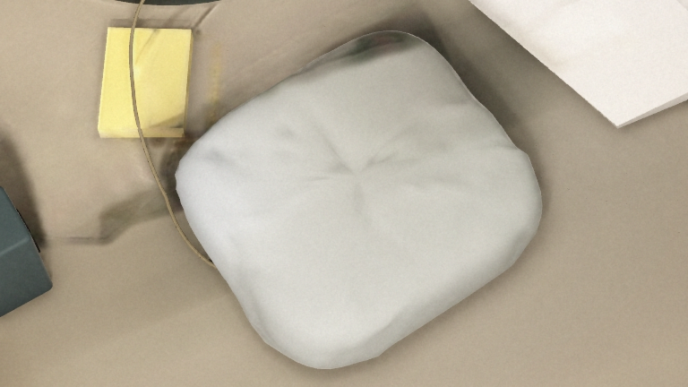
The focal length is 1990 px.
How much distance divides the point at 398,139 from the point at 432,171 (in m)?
0.042

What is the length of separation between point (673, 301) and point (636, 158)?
137 mm

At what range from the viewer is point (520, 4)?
5.845ft

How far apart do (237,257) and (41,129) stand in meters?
0.248

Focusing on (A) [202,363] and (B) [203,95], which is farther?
(B) [203,95]

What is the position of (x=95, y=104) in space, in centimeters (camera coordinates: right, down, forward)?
(-22.3, -8.0, 178.5)

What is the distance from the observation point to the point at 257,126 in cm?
168.7

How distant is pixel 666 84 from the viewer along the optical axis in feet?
5.713

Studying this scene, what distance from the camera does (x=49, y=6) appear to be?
1.831 metres

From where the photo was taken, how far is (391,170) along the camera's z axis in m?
1.663

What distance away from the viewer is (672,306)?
1677 millimetres

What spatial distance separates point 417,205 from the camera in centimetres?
164.7

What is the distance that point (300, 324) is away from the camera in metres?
1.615

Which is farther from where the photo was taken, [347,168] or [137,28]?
[137,28]

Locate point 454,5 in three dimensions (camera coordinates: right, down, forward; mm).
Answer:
(101, -171, 1813)

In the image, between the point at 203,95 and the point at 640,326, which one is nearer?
the point at 640,326

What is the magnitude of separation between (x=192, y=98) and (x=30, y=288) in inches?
9.13
